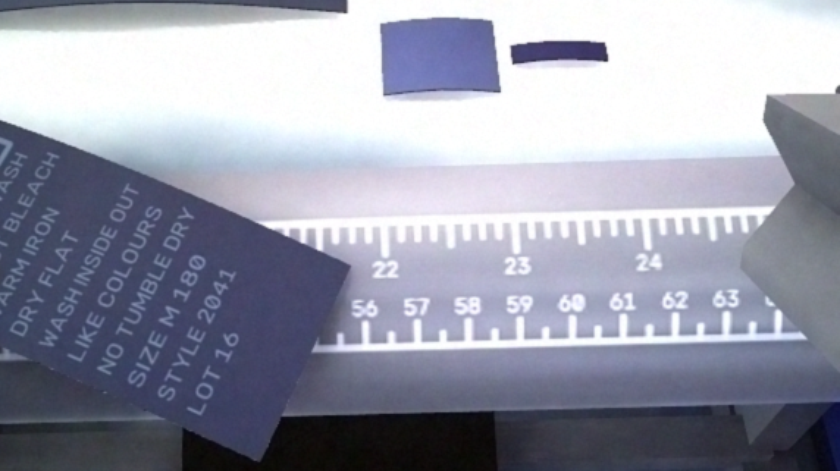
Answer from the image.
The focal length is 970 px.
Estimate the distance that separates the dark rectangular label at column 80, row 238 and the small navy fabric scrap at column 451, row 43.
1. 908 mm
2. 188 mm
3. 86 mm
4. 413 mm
3
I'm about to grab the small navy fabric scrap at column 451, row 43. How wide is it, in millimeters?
24 mm.
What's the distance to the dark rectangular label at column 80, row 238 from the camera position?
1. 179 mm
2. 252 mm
1
